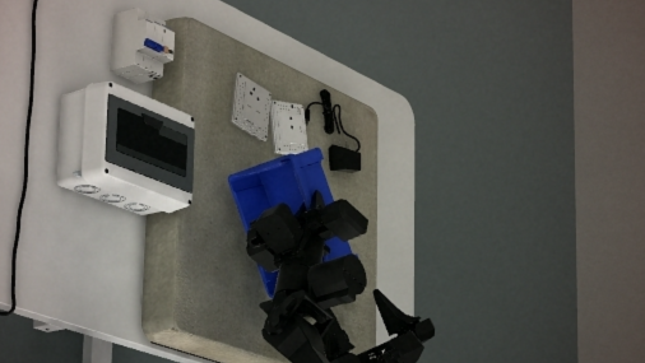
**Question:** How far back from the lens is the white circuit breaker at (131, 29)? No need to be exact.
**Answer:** 2.9 metres

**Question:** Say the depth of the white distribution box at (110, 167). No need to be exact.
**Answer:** 2.7 metres

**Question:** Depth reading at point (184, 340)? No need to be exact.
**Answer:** 2.9 metres

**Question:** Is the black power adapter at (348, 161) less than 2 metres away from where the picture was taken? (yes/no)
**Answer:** no

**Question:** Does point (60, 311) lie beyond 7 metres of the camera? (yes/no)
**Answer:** no

